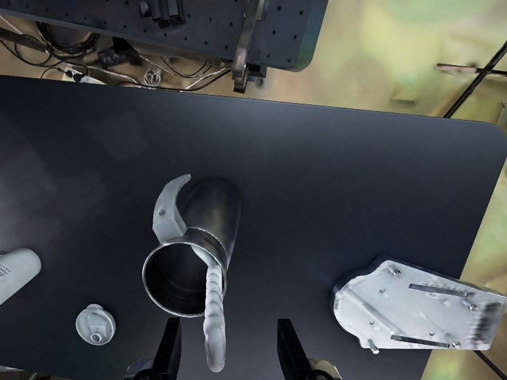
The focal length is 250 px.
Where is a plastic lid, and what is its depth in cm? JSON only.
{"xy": [95, 326], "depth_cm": 55.0}
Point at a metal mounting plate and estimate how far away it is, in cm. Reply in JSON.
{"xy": [427, 300], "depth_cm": 44.1}
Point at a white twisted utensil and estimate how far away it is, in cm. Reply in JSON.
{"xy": [210, 324], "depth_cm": 14.0}
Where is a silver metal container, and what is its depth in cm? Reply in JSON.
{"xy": [186, 273], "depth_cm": 31.6}
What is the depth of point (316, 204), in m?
0.444
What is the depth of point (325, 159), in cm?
42.4
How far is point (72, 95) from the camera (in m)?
0.445
